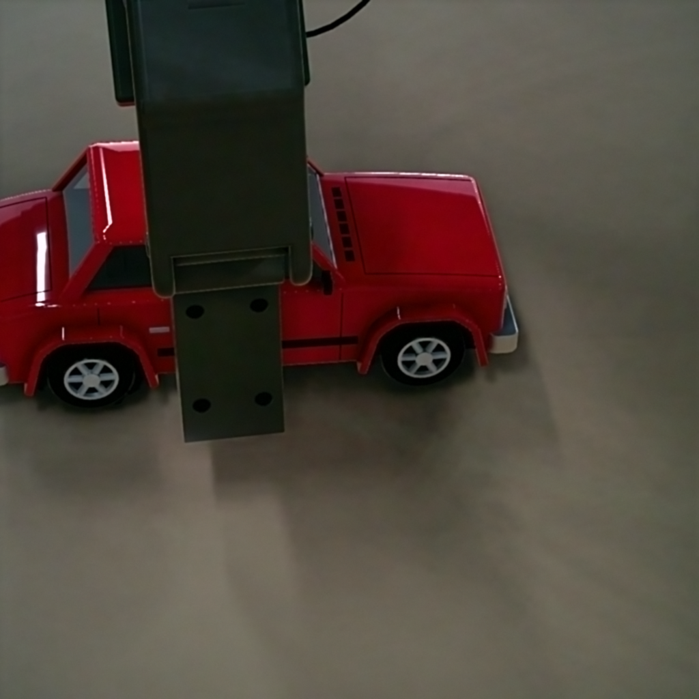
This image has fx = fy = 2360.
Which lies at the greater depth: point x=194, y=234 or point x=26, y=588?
point x=26, y=588

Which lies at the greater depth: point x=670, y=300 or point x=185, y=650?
point x=670, y=300

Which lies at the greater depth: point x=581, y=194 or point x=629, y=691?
point x=581, y=194

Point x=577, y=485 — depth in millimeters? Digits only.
481

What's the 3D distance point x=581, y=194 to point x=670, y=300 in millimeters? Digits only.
41

